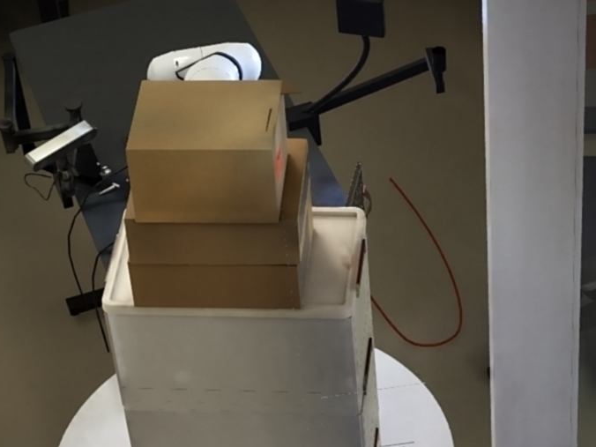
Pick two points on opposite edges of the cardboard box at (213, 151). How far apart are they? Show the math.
True size ≈ 26.5 cm
Edges: (213, 80), (213, 223)
Size in pixels = 223 - 80 = 143 px
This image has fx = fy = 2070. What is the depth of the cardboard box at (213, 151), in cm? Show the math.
Distance = focal length × true size / size in pixels = 2070 × 26.5 / 143 = 383.6 cm
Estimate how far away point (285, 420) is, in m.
4.06
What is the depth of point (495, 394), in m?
4.07
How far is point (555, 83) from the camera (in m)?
3.54
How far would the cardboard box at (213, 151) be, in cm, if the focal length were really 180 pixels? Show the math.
Distance = focal length × true size / size in pixels = 180 × 26.5 / 143 = 33.4 cm
